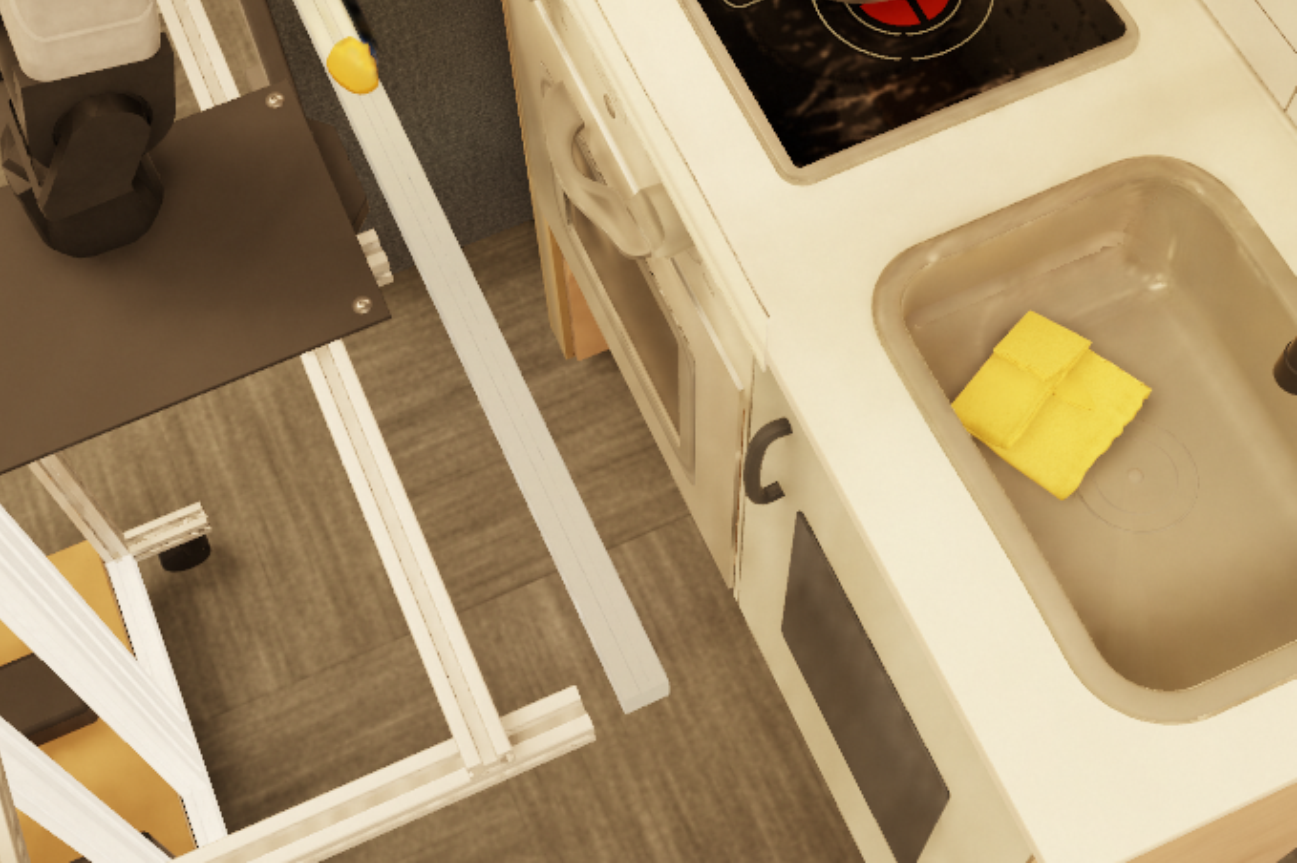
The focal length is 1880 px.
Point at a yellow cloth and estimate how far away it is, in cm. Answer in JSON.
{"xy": [1015, 413], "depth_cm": 89.0}
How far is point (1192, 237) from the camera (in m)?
0.893
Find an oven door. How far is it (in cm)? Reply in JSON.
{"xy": [572, 178], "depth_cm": 107.5}
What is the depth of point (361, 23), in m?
0.912
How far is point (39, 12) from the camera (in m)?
0.714
